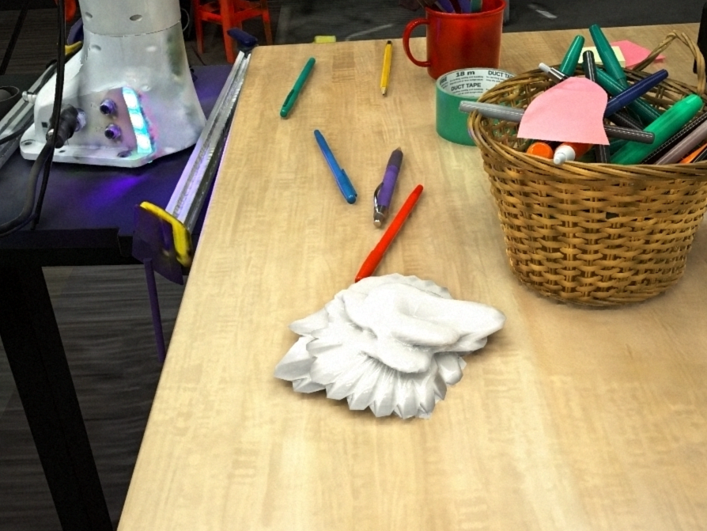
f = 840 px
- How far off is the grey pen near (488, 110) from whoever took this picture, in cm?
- 55.3 cm.
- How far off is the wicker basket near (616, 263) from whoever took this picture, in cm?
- 53.9 cm.
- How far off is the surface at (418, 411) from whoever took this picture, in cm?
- 49.0 cm.
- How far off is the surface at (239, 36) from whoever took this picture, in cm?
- 123.7 cm.
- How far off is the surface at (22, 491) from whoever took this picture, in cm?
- 174.4 cm.
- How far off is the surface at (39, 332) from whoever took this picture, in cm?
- 118.6 cm.
